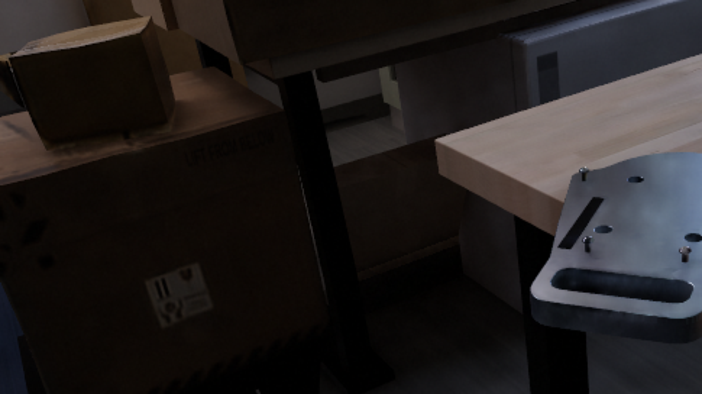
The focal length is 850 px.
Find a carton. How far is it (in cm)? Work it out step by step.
Position in the image: (115, 84)
Edge pixels: (13, 99), (167, 72)
Span in the image = √((167 − 13)² + (99 − 72)²) = 156 px
Physical span ≈ 26.6 cm
Depth = focal length × physical span / span in the image = 850 × 26.6 / 156 = 144.9 cm
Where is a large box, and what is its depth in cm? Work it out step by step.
Position in the image: (110, 313)
Edge pixels: (13, 311), (312, 238)
Span in the image = √((312 − 13)² + (311 − 238)²) = 308 px
Physical span ≈ 53.0 cm
Depth = focal length × physical span / span in the image = 850 × 53.0 / 308 = 146.3 cm
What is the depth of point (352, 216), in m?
1.868
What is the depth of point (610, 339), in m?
1.870
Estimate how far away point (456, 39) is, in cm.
164.7
